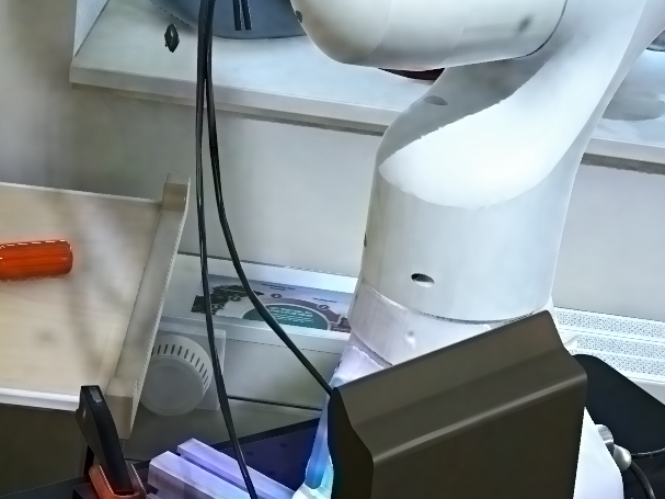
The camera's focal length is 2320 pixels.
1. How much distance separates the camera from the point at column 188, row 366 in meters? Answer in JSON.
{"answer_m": 1.94}
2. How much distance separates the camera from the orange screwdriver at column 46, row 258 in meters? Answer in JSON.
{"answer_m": 1.80}
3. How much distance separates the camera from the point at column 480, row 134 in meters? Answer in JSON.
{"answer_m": 1.26}
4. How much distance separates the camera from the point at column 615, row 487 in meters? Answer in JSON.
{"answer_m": 1.30}
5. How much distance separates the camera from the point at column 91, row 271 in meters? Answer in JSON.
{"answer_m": 1.83}
